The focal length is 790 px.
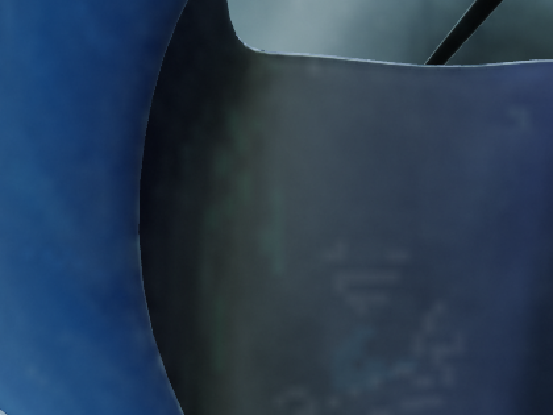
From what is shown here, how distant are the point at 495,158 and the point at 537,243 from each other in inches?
3.14

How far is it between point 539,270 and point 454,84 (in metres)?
0.180

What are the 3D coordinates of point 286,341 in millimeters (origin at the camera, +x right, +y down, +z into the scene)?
(8, 100, 591)

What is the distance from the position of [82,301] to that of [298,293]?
0.292 m

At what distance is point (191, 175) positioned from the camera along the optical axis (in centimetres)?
60.1

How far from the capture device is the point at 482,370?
1.906 ft

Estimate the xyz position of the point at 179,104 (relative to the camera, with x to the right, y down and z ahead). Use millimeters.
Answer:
(-71, -76, 592)

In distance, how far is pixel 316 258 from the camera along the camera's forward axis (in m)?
0.618

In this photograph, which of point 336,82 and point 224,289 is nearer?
point 224,289

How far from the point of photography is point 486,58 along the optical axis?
1.233 metres

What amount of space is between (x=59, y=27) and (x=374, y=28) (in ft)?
3.012

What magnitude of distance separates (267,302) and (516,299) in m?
0.193

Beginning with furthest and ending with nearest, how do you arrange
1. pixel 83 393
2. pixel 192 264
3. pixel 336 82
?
pixel 336 82 → pixel 192 264 → pixel 83 393

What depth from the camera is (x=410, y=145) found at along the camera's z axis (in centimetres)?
65.5

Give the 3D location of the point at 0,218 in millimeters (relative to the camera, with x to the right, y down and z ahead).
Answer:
(-100, 4, 298)

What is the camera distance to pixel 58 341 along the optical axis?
0.295 m

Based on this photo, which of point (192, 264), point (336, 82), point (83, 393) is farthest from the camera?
point (336, 82)

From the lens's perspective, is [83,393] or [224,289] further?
[224,289]

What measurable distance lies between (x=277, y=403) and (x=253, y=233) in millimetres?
131

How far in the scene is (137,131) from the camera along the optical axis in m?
0.427

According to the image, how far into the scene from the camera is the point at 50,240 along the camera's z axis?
0.329 m

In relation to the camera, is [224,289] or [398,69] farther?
[398,69]

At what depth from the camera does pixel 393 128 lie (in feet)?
2.170
